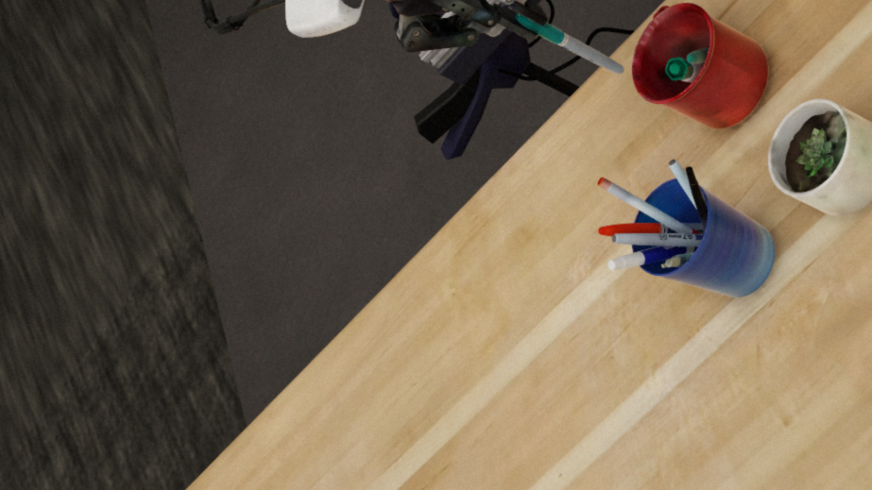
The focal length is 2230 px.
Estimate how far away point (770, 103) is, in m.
1.849
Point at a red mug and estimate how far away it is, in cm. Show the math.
Pixel: (714, 102)
Opposite edges: (640, 37), (761, 97)
Size in the image = √((761 - 640)² + (97 - 37)²) = 135 px
Actual size ≈ 11.3 cm
Depth = focal length · actual size / size in the image = 2230 · 11.3 / 135 = 186.7 cm
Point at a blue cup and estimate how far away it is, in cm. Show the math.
Pixel: (734, 244)
Opposite edges: (694, 285), (742, 213)
Size in the image = √((742 - 694)² + (285 - 213)²) = 87 px
Actual size ≈ 7.0 cm
Depth = focal length · actual size / size in the image = 2230 · 7.0 / 87 = 179.4 cm
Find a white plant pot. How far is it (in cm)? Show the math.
Pixel: (841, 172)
Opposite edges: (806, 203), (852, 112)
Size in the image = √((852 - 806)² + (203 - 112)²) = 102 px
Actual size ≈ 7.8 cm
Depth = focal length · actual size / size in the image = 2230 · 7.8 / 102 = 170.5 cm
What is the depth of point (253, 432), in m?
2.237
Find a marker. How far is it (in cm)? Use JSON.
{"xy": [577, 50], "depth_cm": 175.4}
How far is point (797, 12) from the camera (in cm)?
185.8
